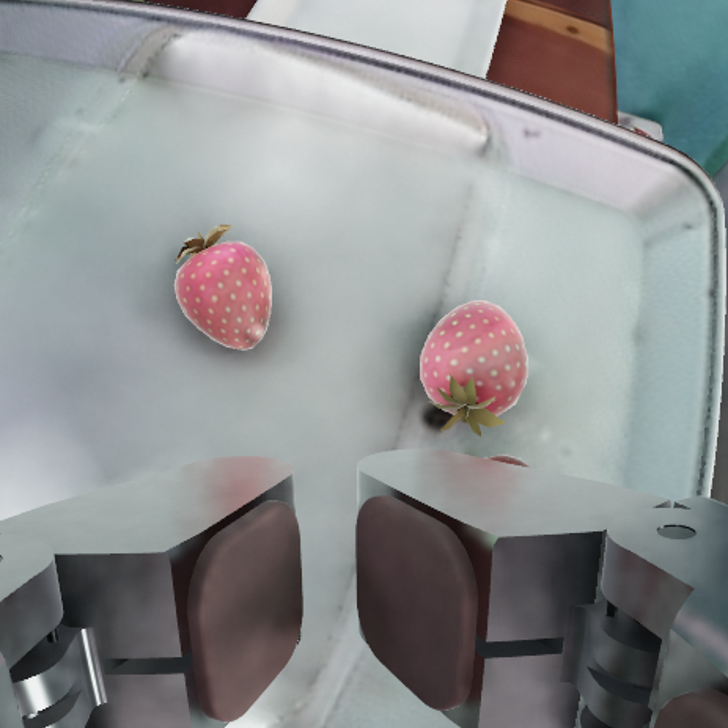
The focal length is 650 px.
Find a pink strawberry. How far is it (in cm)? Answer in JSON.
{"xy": [478, 352], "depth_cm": 16.3}
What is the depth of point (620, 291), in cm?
20.1
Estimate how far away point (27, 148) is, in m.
0.22
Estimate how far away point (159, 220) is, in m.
0.21
